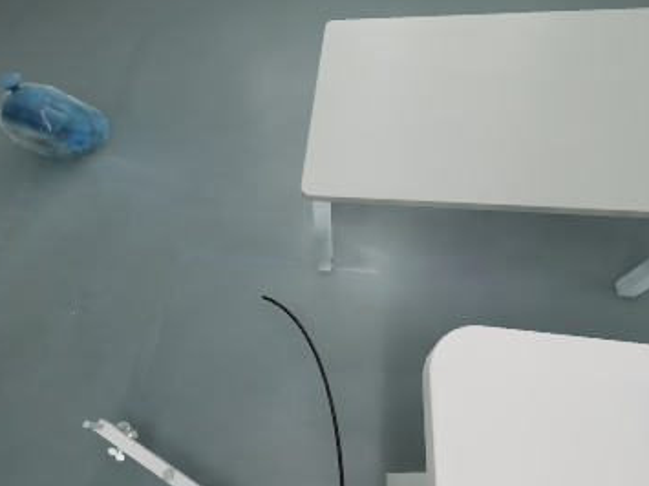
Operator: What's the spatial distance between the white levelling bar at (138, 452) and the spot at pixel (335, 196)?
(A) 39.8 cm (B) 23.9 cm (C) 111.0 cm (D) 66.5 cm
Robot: D
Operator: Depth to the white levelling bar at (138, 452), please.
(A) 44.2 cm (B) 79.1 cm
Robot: B
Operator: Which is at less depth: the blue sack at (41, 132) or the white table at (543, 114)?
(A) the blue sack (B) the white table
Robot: B
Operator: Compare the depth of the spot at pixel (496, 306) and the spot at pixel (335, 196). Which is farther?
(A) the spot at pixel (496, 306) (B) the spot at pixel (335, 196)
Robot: A
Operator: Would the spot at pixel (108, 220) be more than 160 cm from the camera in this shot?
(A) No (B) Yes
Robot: A
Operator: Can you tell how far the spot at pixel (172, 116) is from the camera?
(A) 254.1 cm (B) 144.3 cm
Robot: B
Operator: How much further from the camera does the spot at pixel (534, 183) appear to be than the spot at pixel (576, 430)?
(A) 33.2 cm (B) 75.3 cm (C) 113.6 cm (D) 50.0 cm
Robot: D
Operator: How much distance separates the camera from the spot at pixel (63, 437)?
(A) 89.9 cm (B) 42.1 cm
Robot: A
